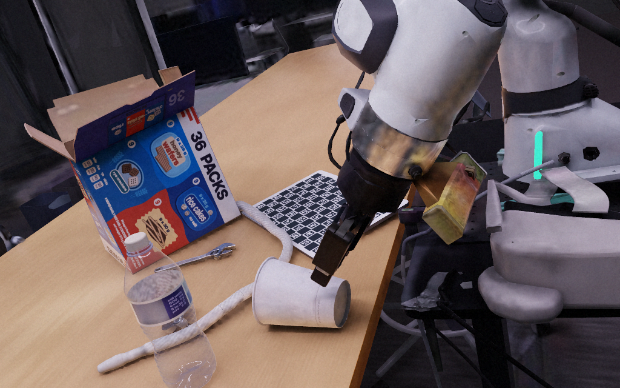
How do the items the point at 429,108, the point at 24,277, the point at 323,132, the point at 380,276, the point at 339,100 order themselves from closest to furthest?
the point at 429,108
the point at 339,100
the point at 380,276
the point at 24,277
the point at 323,132

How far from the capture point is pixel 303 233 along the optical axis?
3.147ft

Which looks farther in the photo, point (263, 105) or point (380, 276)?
point (263, 105)

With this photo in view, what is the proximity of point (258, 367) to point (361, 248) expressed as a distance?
27.8cm

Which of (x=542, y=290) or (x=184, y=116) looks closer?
(x=542, y=290)

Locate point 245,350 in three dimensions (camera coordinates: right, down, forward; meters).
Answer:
(-0.082, 0.200, 0.711)

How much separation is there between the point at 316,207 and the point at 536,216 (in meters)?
0.437

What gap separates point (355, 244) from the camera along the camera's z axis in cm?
60.8

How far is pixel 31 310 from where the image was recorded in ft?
3.170

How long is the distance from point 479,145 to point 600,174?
0.371 meters

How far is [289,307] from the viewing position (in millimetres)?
691

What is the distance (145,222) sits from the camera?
3.249ft

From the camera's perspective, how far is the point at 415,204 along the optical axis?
170.5cm

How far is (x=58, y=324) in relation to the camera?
896mm

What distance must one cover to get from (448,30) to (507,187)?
406mm

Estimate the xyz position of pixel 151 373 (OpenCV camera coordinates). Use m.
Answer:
(-0.205, 0.231, 0.716)

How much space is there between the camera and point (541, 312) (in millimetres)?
618
